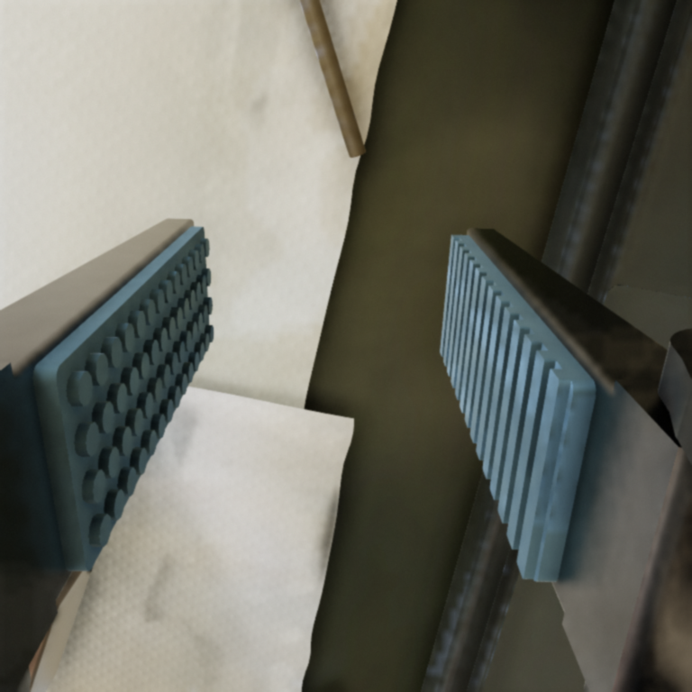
What margin of depth does pixel x=270, y=77 have over pixel x=666, y=156? I need it in centimetres. Use a full sentence. Answer: The range offset of pixel x=270, y=77 beyond pixel x=666, y=156 is 2.6 centimeters.
Who is nearer to the camera, pixel x=441, y=523 or pixel x=500, y=282? Use a full sentence. Answer: Measured from the camera, the closer of pixel x=441, y=523 and pixel x=500, y=282 is pixel x=500, y=282.
how far away is pixel x=429, y=31 from the camera in this shot
I need it in centimetres. Use a full sentence. Answer: The depth of pixel x=429, y=31 is 16.4 centimeters.
i need the depth for pixel x=458, y=338
I need it in centimetres. Use a full sentence. Answer: From the viewpoint of this photo, pixel x=458, y=338 is 9.8 centimeters away.
the camera and pixel x=18, y=133 more than 13 centimeters apart? Reply YES or NO. Answer: YES.
Quick check: how far is pixel x=429, y=31 from pixel x=441, y=523? I need it in centimetres. Use a full sentence. Answer: A string stretched from pixel x=429, y=31 to pixel x=441, y=523 would measure 14.8 centimeters.
Straight-line distance, pixel x=500, y=282 to pixel x=270, y=77? I need it in centimetres. Use a full sentence. Answer: The estimated distance from pixel x=270, y=77 to pixel x=500, y=282 is 11.3 centimeters.
